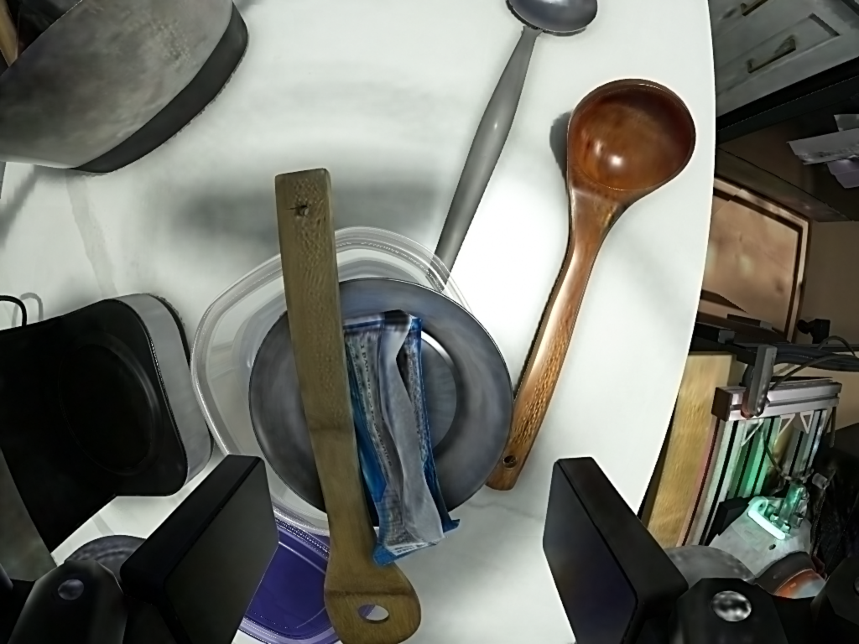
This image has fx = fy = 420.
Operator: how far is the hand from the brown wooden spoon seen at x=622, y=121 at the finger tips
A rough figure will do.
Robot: 24 centimetres
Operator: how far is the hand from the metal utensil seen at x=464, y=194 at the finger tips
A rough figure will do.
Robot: 20 centimetres
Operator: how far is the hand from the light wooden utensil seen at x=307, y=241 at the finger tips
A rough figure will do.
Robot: 13 centimetres
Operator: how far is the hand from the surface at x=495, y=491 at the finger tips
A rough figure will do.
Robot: 23 centimetres
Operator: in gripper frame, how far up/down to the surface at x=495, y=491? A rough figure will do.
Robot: 12 centimetres down
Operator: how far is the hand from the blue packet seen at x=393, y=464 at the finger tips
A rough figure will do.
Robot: 12 centimetres
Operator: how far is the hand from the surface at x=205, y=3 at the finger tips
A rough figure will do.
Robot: 25 centimetres
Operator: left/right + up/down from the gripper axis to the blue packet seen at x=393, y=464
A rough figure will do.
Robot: 1 centimetre to the left / 5 centimetres down
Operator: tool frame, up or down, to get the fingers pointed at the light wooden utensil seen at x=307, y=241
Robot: up
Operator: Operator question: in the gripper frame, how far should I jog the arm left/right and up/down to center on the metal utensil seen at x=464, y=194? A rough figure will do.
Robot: 3 centimetres right, then 8 centimetres up
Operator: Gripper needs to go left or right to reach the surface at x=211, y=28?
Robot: left
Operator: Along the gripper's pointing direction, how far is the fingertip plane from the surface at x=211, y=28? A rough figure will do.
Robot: 14 centimetres
